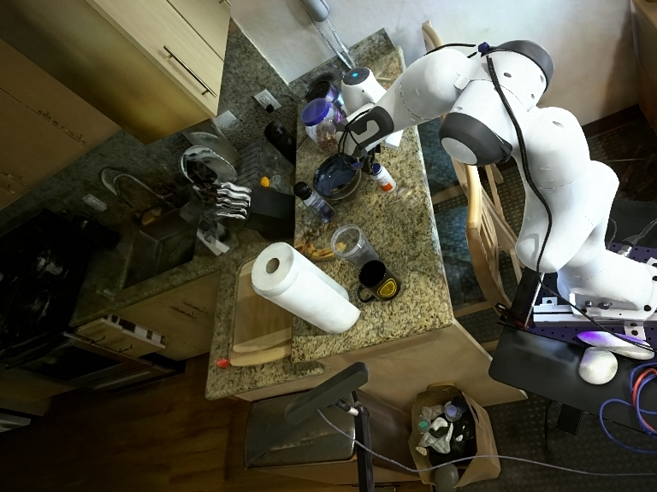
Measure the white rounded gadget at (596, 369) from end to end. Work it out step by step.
Actual size ~ 9.0 cm
Endpoints: (591, 383), (605, 349)
Size in the image = sqrt((605 - 591)**2 + (383 - 349)**2) = 37 px
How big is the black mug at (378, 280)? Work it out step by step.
Actual size ~ 12.1 cm
Endpoints: (359, 300), (390, 269)
Size in the image = sqrt((390 - 359)**2 + (300 - 269)**2) = 44 px
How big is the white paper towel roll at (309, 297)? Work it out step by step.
Actual size ~ 33.0 cm
Endpoints: (257, 256), (348, 328)
Size in the image = sqrt((348 - 257)**2 + (328 - 256)**2) = 116 px
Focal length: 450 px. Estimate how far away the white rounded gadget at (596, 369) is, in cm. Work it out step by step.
Depth = focal length * actual size / size in the image = 450 * 9.0 / 37 = 109.5 cm
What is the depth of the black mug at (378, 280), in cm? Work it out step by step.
Depth = focal length * actual size / size in the image = 450 * 12.1 / 44 = 123.8 cm
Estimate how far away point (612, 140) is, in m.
2.19
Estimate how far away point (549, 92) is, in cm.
203.0
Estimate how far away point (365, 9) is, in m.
1.70
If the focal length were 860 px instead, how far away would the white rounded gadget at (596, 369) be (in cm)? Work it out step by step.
Depth = focal length * actual size / size in the image = 860 * 9.0 / 37 = 209.2 cm
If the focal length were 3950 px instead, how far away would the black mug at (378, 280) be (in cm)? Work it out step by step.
Depth = focal length * actual size / size in the image = 3950 * 12.1 / 44 = 1086.2 cm
